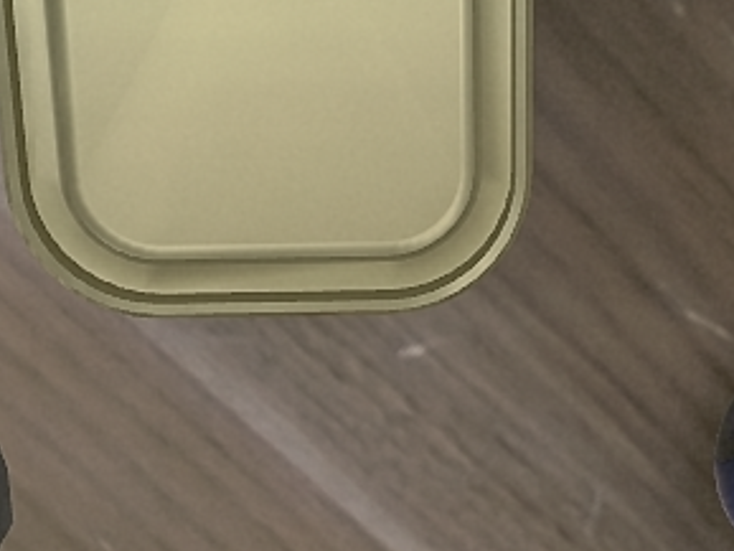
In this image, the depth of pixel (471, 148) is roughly 19 centimetres.
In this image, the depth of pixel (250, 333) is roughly 28 centimetres.
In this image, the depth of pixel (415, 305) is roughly 19 centimetres.
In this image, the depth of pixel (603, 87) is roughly 27 centimetres.
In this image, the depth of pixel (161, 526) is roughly 29 centimetres.
